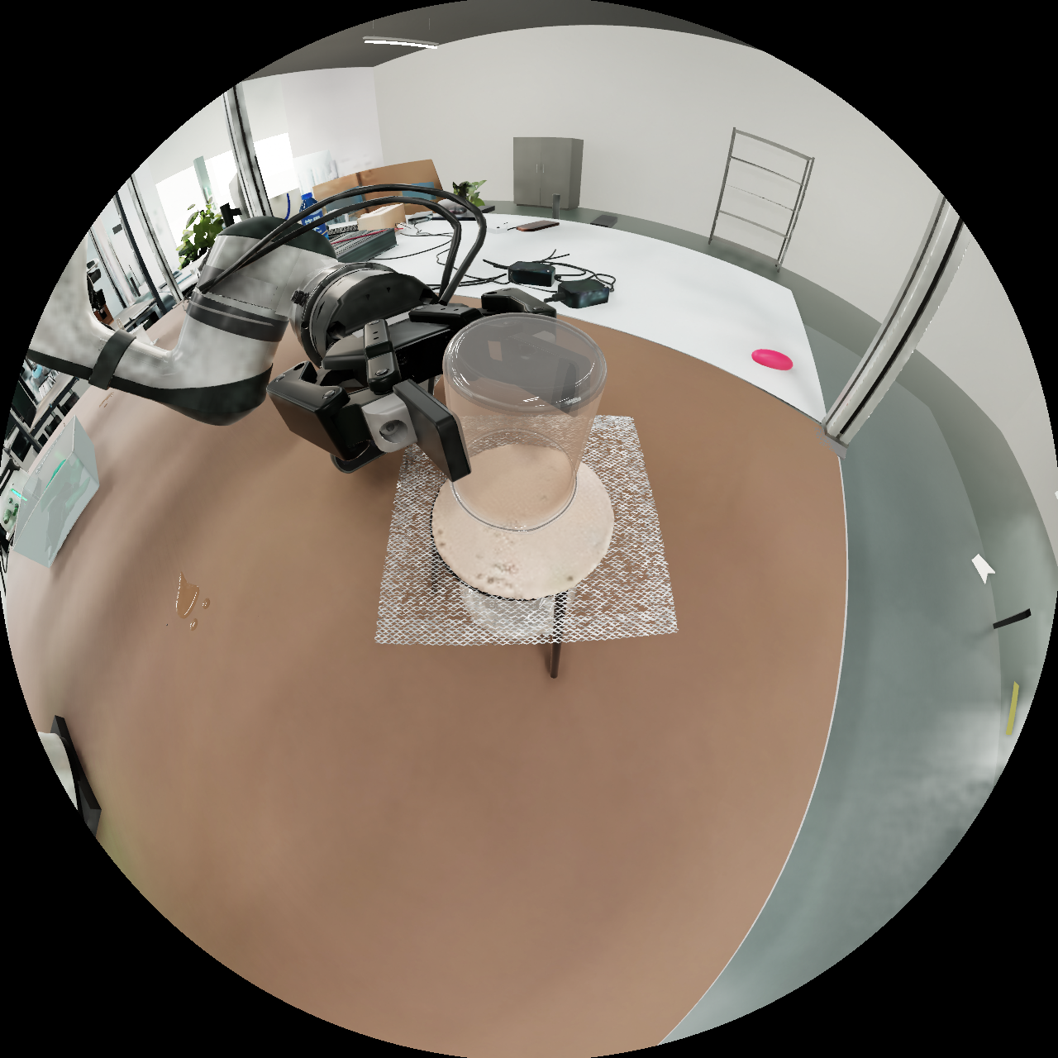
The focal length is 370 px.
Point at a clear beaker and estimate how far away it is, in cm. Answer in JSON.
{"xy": [512, 423], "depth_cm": 8.3}
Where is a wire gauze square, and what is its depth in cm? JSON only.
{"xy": [545, 569], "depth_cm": 14.9}
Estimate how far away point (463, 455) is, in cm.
10.3
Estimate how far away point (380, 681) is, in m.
0.24
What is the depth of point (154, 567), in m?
0.28
